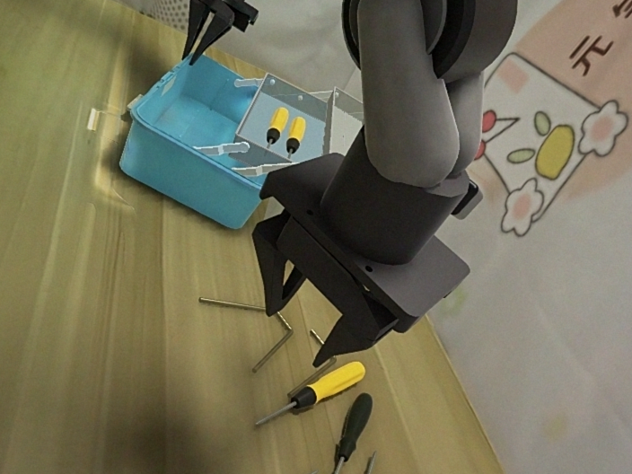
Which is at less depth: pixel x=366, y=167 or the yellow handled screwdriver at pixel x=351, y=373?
Pixel x=366, y=167
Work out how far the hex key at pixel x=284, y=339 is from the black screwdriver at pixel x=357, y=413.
91 millimeters
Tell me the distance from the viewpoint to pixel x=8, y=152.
475 millimeters
